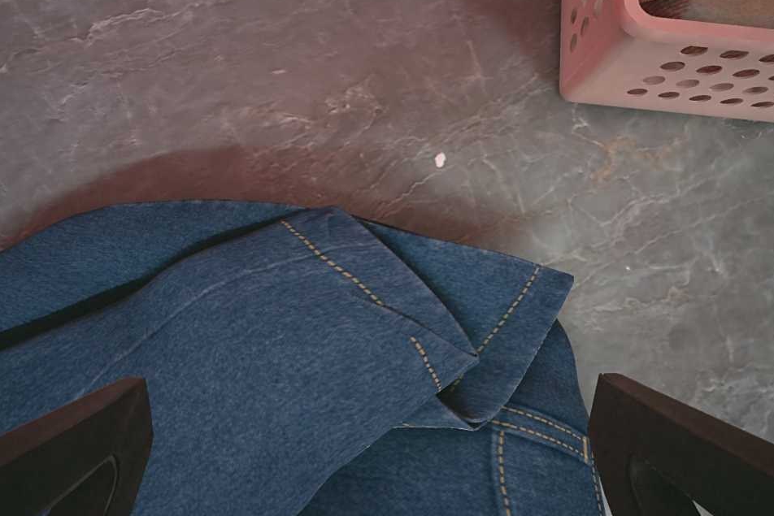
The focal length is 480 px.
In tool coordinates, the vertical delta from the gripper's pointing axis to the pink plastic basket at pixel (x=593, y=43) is 6 centimeters up.
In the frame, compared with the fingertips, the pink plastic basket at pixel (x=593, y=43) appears higher.
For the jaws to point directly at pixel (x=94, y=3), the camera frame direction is up.
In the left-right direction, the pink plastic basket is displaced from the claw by 10 centimeters right.
